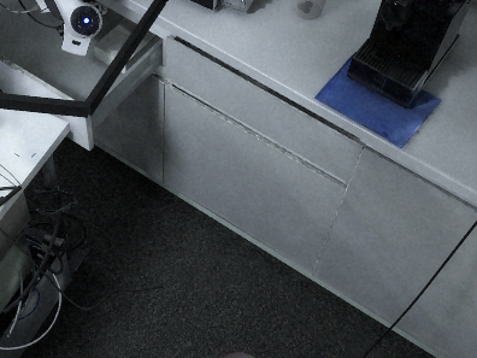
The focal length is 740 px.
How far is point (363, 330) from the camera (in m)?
2.466
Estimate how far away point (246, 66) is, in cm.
184.1
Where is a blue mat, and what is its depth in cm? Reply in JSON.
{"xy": [366, 113], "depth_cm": 178.2}
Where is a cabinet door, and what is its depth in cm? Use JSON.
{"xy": [300, 209], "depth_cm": 216.8}
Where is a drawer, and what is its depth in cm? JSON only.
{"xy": [264, 106], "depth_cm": 192.3}
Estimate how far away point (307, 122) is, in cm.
186.9
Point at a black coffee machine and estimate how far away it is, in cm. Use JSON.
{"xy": [407, 43], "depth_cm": 175.8}
